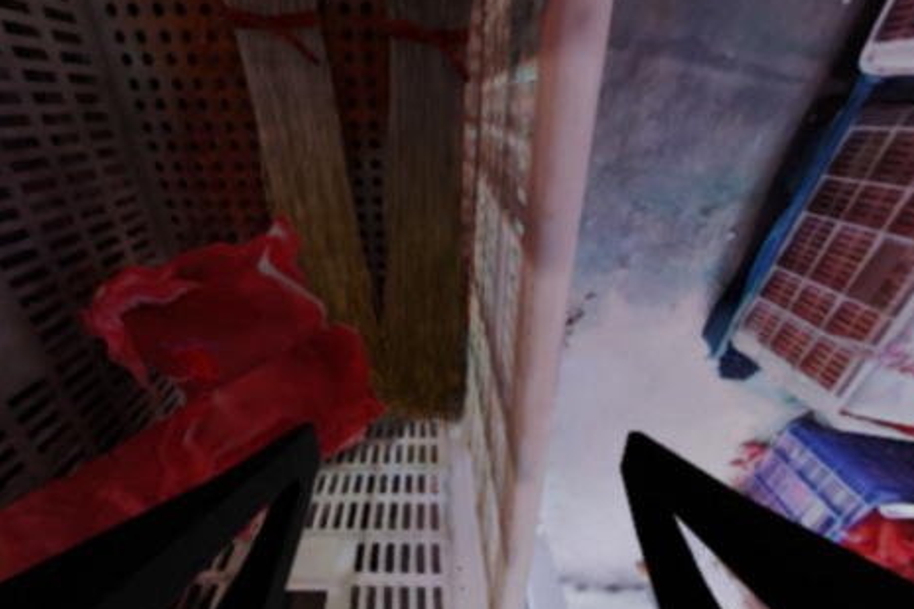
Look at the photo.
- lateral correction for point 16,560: Left: 0.313m
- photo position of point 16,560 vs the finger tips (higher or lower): Lower
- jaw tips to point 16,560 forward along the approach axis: 0.078m
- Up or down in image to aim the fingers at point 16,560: Down
